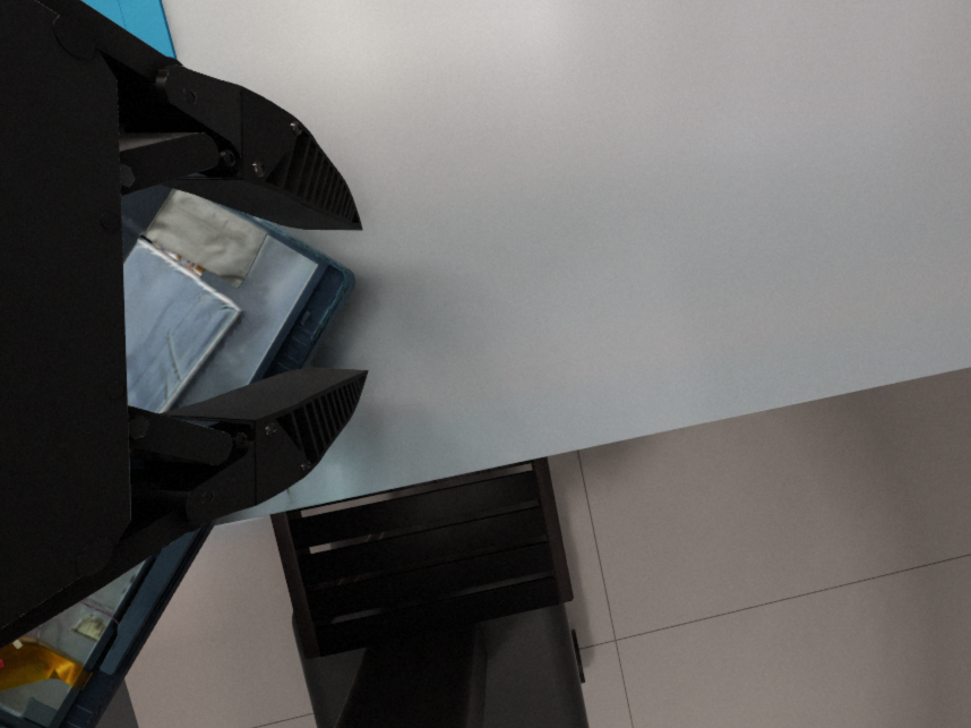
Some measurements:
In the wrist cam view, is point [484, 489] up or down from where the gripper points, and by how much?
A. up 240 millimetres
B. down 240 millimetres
B

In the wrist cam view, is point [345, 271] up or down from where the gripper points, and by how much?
up 12 millimetres

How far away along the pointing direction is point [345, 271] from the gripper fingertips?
5 millimetres

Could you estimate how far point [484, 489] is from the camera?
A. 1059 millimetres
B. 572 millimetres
B

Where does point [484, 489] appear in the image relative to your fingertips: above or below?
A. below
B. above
A

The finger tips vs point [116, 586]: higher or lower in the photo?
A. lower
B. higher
B

